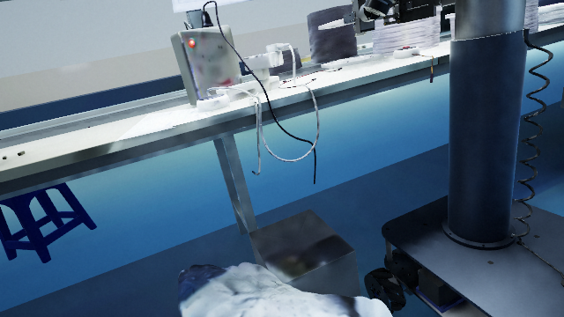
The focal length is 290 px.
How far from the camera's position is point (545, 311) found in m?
0.634

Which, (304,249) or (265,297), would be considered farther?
(304,249)

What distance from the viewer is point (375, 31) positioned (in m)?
1.250

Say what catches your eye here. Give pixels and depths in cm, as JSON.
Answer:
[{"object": "paper sheet", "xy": [164, 120], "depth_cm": 74.2}, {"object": "short white cylinder", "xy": [208, 100], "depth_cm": 73.4}]

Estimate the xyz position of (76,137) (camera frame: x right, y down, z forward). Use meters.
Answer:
(-0.549, -0.055, 0.775)

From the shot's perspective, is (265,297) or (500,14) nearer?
(500,14)

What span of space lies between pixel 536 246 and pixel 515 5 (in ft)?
2.073

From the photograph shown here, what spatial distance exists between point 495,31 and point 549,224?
622 mm

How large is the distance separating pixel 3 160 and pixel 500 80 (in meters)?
1.155

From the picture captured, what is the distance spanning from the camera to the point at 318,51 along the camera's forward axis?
1.594m

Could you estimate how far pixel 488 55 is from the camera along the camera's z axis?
658 millimetres

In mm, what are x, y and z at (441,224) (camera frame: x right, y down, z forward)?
(520, 213, 944)

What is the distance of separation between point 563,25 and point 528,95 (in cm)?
72.2

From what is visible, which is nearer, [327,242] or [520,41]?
[520,41]

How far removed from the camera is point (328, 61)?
1.592 metres

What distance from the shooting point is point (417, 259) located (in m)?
0.842

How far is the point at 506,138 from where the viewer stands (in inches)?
28.28

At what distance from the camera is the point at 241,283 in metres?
0.802
